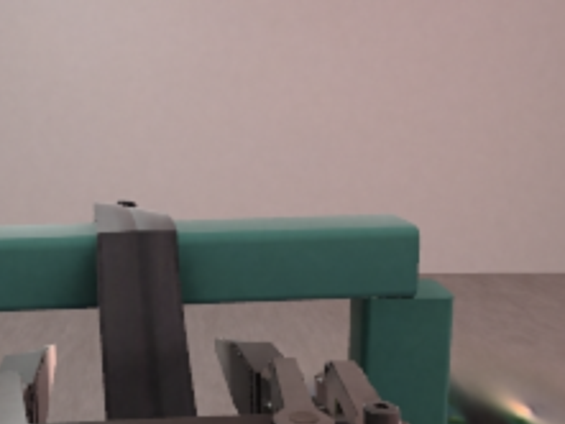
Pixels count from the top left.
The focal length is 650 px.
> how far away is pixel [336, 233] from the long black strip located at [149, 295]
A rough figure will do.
Approx. 8 cm
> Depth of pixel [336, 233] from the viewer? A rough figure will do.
Approx. 27 cm
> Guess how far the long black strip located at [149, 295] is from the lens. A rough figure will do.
Approx. 24 cm
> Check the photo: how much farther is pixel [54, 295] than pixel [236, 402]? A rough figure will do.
Approx. 5 cm
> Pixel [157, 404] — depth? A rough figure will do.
Approx. 22 cm
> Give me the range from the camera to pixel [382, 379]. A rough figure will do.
Approx. 29 cm
